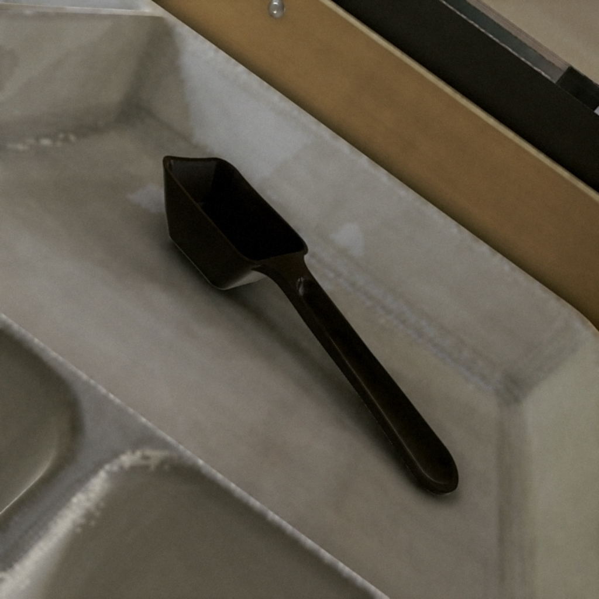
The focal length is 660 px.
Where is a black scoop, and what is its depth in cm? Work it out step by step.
Location: (222, 235)
Edge pixels: (162, 161), (458, 475)
Span in pixels = √((458 − 162)² + (475 − 161)²) = 432 px
Physical span ≈ 14.9 cm
Depth = focal length × physical span / span in pixels = 660 × 14.9 / 432 = 22.8 cm
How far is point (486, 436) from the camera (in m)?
0.260
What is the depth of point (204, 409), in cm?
18.2
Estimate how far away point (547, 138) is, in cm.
29.0
